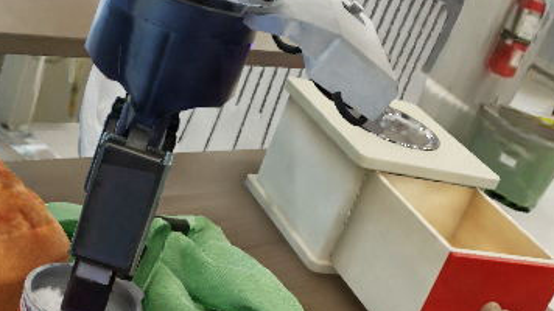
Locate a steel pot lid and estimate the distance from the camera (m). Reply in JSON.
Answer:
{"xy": [400, 122], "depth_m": 0.840}

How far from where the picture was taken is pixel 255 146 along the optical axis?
1.372m

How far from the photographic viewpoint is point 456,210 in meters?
0.809

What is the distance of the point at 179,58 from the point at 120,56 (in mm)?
28

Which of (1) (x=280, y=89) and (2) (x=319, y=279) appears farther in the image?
(1) (x=280, y=89)

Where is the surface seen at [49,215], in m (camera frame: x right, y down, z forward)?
(-0.138, 0.036, 0.582)

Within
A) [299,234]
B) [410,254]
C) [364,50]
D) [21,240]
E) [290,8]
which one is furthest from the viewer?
[299,234]

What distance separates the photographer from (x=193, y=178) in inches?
33.88

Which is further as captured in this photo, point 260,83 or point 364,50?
point 260,83

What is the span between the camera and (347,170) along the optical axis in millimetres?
759

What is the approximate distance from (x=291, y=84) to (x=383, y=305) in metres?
0.225

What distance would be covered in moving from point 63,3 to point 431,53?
2.279 ft

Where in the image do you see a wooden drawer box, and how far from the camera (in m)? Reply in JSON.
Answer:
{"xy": [318, 179], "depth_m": 0.793}

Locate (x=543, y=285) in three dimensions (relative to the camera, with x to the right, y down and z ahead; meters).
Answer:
(0.199, 0.097, 0.709)

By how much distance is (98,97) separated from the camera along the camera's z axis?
1.414 m

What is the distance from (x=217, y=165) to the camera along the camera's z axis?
906mm

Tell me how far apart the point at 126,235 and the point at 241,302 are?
22.2 cm

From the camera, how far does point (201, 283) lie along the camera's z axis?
2.140 ft

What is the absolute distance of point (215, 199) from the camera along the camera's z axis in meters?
0.835
